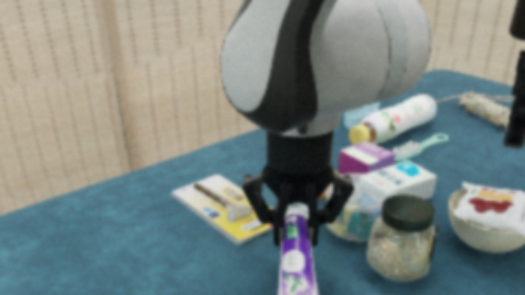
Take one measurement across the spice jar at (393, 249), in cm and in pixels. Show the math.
Actual size ≈ 7.6 cm
Endpoints: (368, 246), (432, 254)
Size in the image = √((432 - 368)² + (254 - 246)²) = 64 px
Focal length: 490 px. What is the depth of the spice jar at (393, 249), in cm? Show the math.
Depth = focal length · actual size / size in the image = 490 · 7.6 / 64 = 58.2 cm
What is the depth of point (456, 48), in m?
1.590
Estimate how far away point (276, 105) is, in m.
0.360
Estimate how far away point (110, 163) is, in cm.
142.1
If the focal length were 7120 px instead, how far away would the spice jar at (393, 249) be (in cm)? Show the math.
Depth = focal length · actual size / size in the image = 7120 · 7.6 / 64 = 845.5 cm
